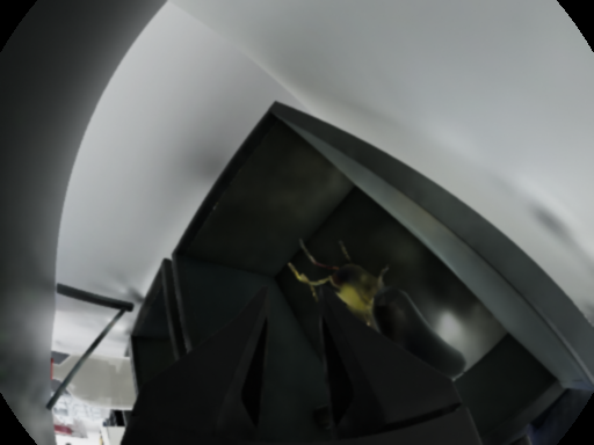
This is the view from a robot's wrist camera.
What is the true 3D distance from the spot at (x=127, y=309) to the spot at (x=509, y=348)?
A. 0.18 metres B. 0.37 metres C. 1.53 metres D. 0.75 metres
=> B
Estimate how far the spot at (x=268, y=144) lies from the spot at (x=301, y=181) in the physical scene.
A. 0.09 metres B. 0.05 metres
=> B
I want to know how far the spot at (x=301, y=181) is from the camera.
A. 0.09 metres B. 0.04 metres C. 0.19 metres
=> C
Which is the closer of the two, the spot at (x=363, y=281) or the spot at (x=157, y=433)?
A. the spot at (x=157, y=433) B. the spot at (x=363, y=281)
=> A
